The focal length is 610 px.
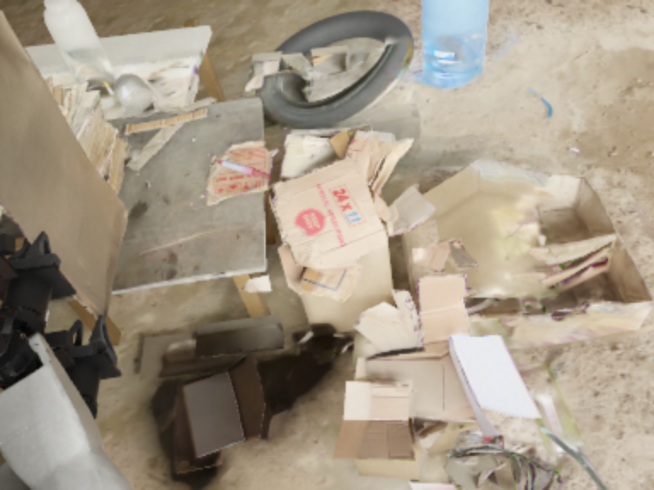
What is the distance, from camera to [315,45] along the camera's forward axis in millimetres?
2361

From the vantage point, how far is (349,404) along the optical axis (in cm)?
127.2

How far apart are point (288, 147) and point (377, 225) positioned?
0.287m

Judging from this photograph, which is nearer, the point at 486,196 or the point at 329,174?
the point at 329,174

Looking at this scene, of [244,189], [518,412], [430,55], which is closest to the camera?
[518,412]

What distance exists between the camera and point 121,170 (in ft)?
4.587

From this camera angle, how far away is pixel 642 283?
1.428 meters

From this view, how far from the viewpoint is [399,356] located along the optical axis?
134.9cm

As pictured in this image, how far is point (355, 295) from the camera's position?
4.749 feet

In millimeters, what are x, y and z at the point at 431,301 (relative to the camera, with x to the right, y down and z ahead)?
(222, 121, 1299)

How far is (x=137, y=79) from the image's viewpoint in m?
1.515

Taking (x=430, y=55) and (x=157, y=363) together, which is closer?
(x=157, y=363)

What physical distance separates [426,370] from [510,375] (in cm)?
17.2

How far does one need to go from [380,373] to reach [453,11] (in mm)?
1239

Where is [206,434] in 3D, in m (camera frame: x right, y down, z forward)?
(-0.278, 0.439, 1.421)

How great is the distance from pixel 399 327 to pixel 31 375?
79.7 centimetres

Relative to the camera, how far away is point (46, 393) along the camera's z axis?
2.410ft
